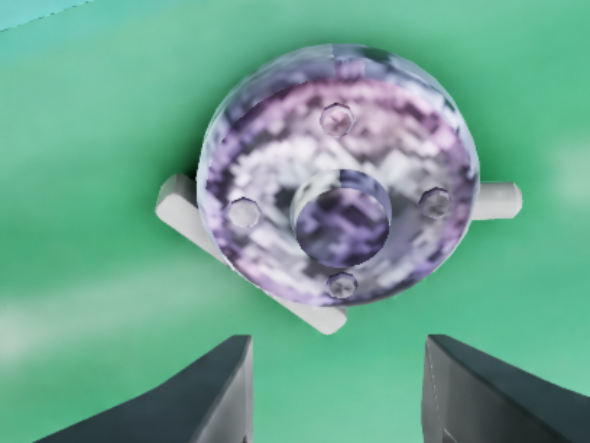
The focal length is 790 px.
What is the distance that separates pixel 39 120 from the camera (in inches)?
5.86

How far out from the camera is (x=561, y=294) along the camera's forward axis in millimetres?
172

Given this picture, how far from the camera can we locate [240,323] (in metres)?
0.175

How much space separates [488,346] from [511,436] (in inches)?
4.35

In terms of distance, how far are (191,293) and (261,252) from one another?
3.0 centimetres

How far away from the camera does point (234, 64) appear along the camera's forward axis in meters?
0.143

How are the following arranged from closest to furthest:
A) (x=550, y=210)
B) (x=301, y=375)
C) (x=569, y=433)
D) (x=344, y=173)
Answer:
(x=569, y=433)
(x=344, y=173)
(x=550, y=210)
(x=301, y=375)

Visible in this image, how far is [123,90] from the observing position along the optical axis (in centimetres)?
14.6

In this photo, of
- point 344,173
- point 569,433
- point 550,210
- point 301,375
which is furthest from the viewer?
point 301,375

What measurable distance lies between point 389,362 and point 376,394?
1.0cm

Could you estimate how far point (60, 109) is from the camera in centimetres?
14.8

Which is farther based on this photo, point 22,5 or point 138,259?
point 138,259

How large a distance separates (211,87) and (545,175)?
6.8cm

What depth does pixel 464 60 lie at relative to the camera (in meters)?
0.143

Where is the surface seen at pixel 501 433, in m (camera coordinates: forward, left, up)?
(0.075, -0.019, -0.020)

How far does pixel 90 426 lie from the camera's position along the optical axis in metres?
0.064

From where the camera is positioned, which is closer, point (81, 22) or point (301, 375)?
point (81, 22)

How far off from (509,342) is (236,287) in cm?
6.3

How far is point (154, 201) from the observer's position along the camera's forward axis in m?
0.158

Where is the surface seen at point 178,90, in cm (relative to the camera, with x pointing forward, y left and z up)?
(14.6, 2.2, 2.4)

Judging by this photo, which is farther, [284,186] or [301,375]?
[301,375]

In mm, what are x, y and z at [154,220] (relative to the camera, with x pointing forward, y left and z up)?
(161, 29, 0)
